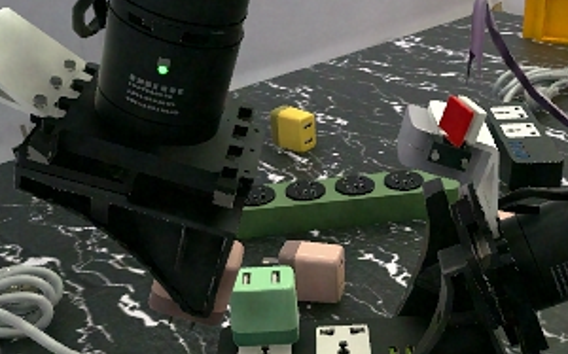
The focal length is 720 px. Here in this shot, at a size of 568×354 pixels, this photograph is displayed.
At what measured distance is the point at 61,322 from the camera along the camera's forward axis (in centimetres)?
54.2

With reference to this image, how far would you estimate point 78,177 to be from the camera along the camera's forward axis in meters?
0.32

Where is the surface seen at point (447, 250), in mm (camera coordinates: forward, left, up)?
(377, -87, -39)

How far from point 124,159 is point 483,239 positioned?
0.19m

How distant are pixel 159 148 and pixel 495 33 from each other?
0.23 metres

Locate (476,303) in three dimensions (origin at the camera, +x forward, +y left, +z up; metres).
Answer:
(0.370, -0.100, -0.066)

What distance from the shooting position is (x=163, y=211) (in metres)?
0.32

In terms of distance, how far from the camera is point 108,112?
318 millimetres

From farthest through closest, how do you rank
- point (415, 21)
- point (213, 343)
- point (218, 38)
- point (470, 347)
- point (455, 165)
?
point (415, 21)
point (213, 343)
point (470, 347)
point (455, 165)
point (218, 38)

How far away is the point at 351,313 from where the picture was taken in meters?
0.53

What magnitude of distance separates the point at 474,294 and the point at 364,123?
49.7 cm

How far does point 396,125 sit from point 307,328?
0.42 m

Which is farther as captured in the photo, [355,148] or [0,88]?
[355,148]

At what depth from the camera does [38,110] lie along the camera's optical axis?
1.046 feet

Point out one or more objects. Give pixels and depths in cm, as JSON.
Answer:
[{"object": "yellow block", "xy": [286, 125], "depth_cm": 77.9}, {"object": "green plug", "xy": [273, 322], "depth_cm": 44.0}, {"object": "pink block", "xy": [311, 265], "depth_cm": 52.1}]

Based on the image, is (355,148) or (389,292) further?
(355,148)

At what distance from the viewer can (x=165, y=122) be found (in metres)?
0.31

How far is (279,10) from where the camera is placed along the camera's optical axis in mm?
1020
